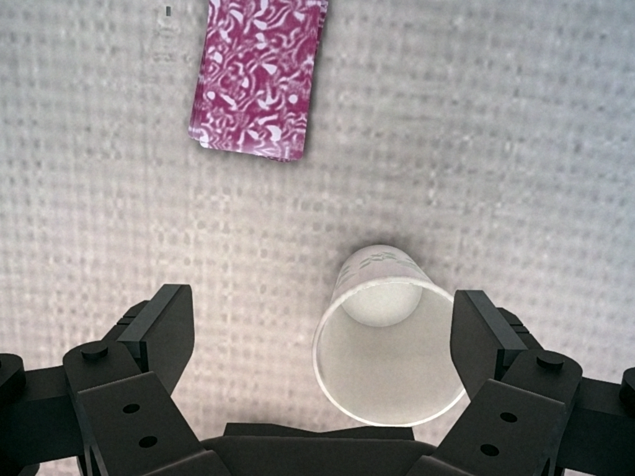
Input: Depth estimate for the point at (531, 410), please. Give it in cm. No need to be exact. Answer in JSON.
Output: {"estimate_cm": 8}
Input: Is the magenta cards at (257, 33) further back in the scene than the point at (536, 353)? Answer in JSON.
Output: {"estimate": true}
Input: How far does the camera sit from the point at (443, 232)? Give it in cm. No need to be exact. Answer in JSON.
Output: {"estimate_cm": 30}
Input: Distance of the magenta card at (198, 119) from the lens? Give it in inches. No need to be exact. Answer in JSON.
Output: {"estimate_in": 11}
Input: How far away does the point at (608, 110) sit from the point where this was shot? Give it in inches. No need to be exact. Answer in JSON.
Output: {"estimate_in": 11}
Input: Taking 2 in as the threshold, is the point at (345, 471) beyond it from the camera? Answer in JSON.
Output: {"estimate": true}
